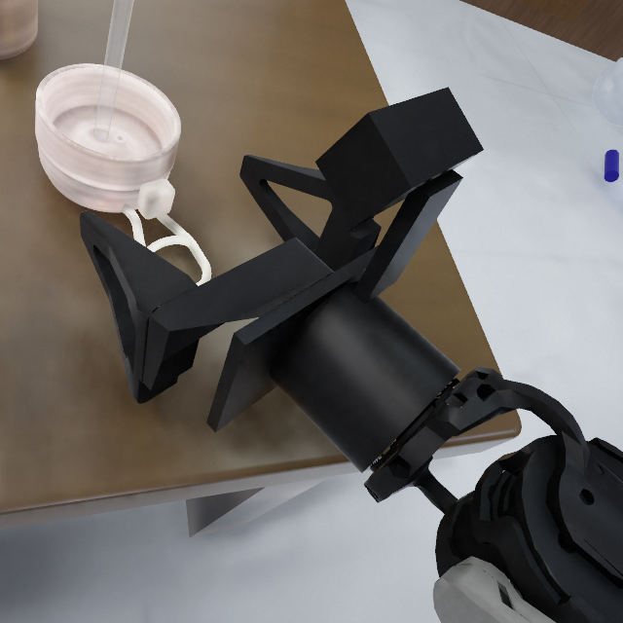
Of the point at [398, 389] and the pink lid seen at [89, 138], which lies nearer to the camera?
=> point at [398, 389]
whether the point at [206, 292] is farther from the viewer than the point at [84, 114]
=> no
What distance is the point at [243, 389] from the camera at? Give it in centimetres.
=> 19.2
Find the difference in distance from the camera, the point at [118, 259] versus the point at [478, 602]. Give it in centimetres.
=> 2.9
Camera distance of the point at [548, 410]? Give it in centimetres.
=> 16.4
